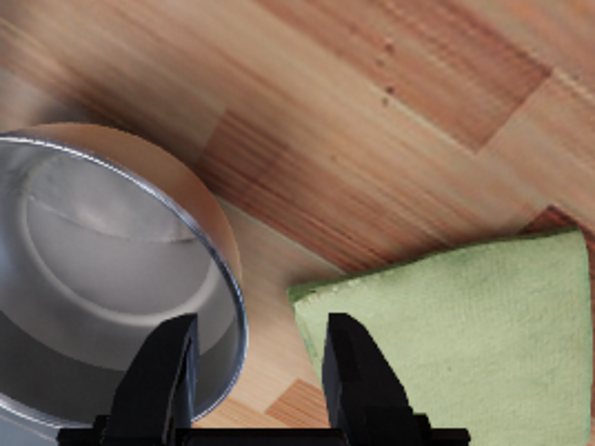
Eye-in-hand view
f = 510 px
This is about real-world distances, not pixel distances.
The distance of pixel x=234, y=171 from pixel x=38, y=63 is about 3 inches.
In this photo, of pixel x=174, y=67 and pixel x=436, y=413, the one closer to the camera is pixel x=174, y=67.
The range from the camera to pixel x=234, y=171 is 7 inches.
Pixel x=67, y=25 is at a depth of 6 inches.
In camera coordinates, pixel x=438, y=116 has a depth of 6 inches.
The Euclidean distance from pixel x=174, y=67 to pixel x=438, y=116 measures 3 inches.
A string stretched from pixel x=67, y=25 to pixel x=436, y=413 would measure 8 inches.
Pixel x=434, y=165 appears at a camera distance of 7 inches.
